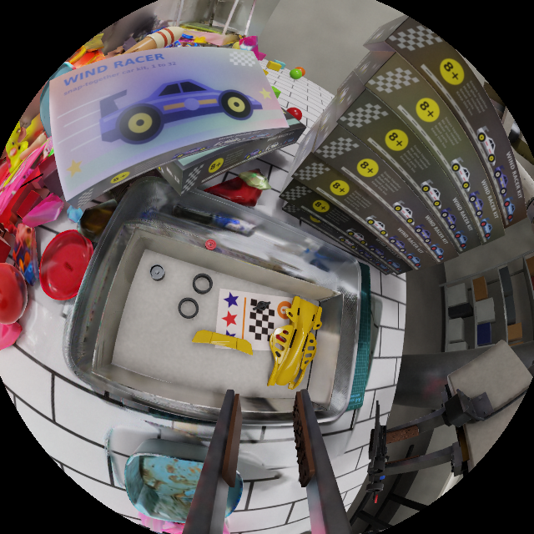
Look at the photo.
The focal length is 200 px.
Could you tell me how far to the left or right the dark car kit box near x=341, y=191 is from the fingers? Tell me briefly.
About 0.080 meters to the right.
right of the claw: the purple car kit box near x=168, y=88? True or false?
False.
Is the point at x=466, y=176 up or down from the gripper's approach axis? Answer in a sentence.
In the gripper frame, the vertical direction toward the point at x=466, y=176 is up.
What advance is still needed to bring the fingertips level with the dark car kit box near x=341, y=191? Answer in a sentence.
The dark car kit box near x=341, y=191 is 0.128 meters ahead.
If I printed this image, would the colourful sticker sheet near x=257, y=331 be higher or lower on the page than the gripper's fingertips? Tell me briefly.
In the image, the colourful sticker sheet near x=257, y=331 appears higher than the gripper's fingertips.
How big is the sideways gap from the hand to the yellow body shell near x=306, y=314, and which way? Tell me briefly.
About 0.046 meters to the right.
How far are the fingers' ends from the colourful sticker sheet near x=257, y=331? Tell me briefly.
0.118 meters.
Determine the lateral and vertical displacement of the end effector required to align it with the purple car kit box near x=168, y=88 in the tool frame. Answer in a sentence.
The alignment correction needed for the purple car kit box near x=168, y=88 in the end effector's frame is 0.083 meters to the left and 0.221 meters up.
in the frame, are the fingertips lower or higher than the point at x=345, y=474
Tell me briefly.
The fingertips are higher in the frame.
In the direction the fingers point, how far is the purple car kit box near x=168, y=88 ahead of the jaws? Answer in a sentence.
It's 0.054 meters.
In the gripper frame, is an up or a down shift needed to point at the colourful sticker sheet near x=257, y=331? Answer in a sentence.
In the tool frame, pointing straight at the colourful sticker sheet near x=257, y=331 requires the gripper to move down.
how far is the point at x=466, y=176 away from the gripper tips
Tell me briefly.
Around 0.247 meters, I'd say.
